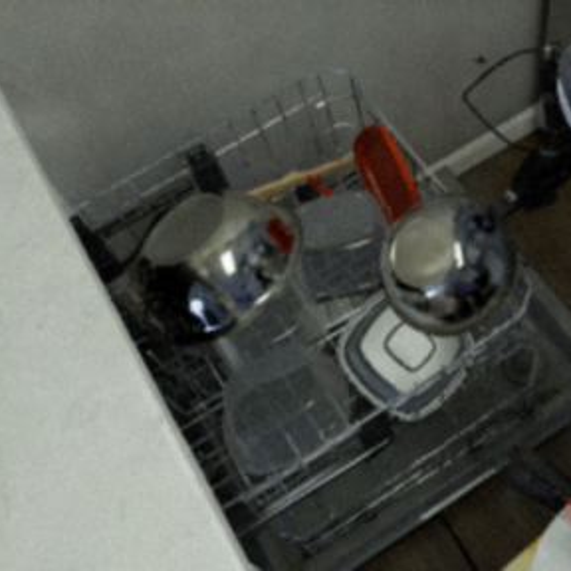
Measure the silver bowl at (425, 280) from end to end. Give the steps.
Real span ≈ 19.3 cm
Endpoints: (396, 316), (494, 218)
Span in pixels = √((494 - 396)² + (316 - 218)²) = 139 px
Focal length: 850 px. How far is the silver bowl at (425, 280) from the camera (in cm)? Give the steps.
Distance from the camera = focal length × real span / span in pixels = 850 × 19.3 / 139 = 118.0 cm
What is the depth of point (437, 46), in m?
1.61
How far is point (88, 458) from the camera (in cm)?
84.0
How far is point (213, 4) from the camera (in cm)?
124.7
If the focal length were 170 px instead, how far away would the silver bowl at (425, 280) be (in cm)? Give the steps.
Distance from the camera = focal length × real span / span in pixels = 170 × 19.3 / 139 = 23.6 cm
